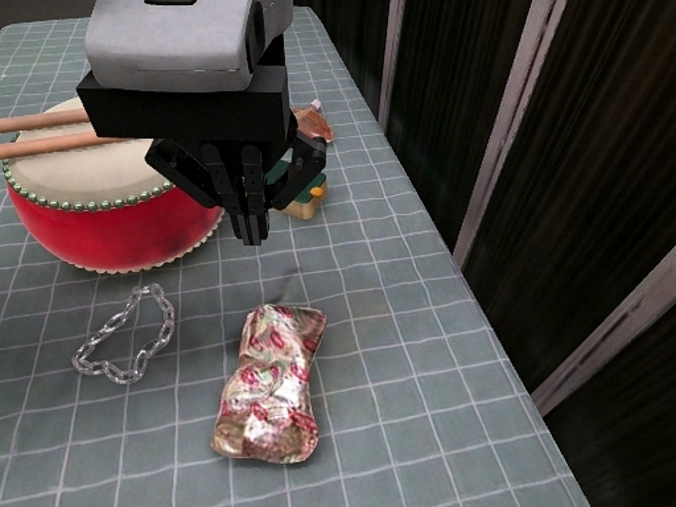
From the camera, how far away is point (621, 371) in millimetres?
697

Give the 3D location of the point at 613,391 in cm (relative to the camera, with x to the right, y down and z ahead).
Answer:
(43.9, 22.0, 70.6)

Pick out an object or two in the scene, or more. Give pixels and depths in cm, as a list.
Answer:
- wooden drumstick (85, 139): 47.0 cm
- clear plastic chain (83, 349): 45.9 cm
- shiny foil packet (267, 417): 39.0 cm

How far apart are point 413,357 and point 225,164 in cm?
29.1

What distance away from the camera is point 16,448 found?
0.401 metres

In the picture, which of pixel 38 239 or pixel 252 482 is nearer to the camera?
pixel 252 482

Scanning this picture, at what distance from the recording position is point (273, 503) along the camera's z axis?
1.252 ft

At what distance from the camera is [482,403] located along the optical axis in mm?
444

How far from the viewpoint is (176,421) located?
0.424 metres

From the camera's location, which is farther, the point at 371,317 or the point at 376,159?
the point at 376,159

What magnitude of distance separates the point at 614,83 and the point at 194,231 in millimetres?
630

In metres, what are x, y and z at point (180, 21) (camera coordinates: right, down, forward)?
(-0.063, -0.092, 0.177)

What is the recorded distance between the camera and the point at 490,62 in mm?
947

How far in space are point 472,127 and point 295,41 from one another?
1.510 feet

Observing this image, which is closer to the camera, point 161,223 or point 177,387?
point 177,387

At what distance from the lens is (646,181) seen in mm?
626

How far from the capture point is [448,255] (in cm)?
57.0

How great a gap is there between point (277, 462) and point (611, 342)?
60.2cm
